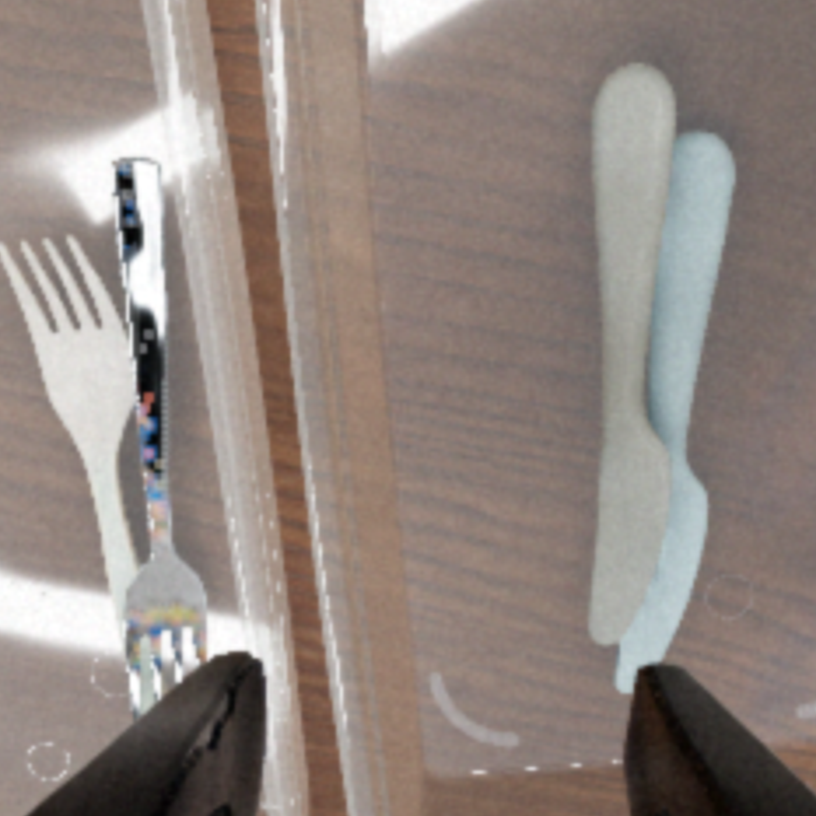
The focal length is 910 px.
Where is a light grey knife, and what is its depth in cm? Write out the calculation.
Location: (632, 530)
Opposite edges: (630, 626), (634, 63)
Size in pixels = sqrt((634 - 630)**2 + (626 - 63)**2) = 563 px
Physical size ~ 16.3 cm
Depth = focal length * physical size / size in pixels = 910 * 16.3 / 563 = 26.3 cm
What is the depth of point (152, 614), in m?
0.272
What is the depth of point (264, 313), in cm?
26.0
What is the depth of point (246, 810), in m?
0.087
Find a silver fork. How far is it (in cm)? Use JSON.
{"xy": [141, 232], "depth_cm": 24.4}
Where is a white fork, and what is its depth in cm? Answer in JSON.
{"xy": [99, 415], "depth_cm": 25.9}
